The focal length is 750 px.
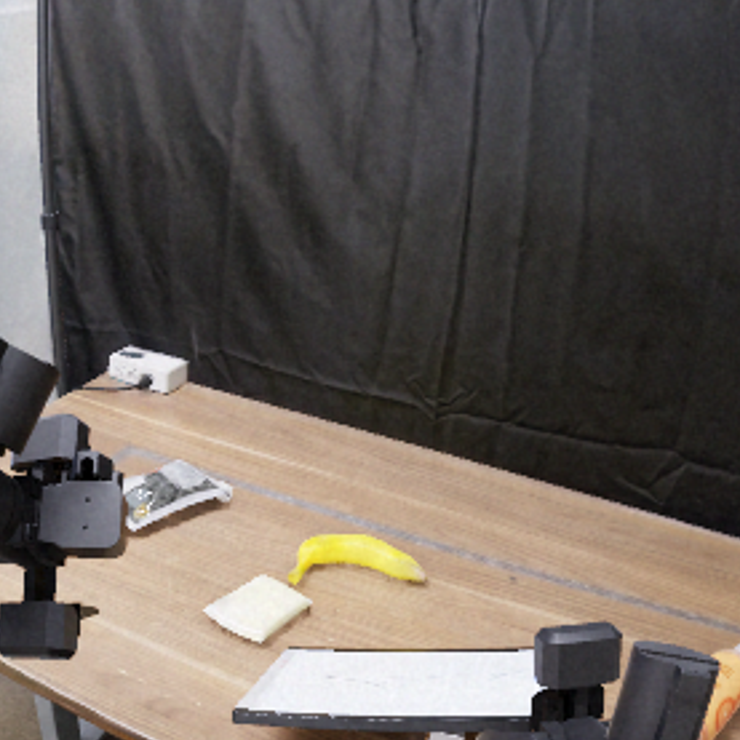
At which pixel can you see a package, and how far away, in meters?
[166,482], 0.974 meters

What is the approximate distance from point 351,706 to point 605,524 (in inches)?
25.94

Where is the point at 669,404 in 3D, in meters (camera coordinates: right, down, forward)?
(0.478, 0.048, 1.138)

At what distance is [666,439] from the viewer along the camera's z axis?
116.0 centimetres

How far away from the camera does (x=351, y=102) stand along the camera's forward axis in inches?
44.37

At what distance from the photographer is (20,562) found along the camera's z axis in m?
0.47

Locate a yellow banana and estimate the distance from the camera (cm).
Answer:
[372,551], 93.2 cm

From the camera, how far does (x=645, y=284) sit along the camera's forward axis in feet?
3.58

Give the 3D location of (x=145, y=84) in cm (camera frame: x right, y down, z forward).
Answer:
(-36.8, -49.3, 118.0)

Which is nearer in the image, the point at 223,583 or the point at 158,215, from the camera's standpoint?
the point at 223,583

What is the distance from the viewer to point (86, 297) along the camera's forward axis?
136.8 cm

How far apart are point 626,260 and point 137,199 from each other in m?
0.83

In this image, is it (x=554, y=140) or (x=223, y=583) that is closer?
(x=223, y=583)

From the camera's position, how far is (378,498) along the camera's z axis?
110.6cm

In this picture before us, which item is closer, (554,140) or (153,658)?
(153,658)

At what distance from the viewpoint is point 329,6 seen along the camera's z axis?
107.8 cm

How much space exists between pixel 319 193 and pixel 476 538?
1.913ft

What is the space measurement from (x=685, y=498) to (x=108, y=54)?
4.048 feet

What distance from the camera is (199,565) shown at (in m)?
0.90

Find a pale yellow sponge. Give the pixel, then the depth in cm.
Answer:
[241, 605], 81.4 cm
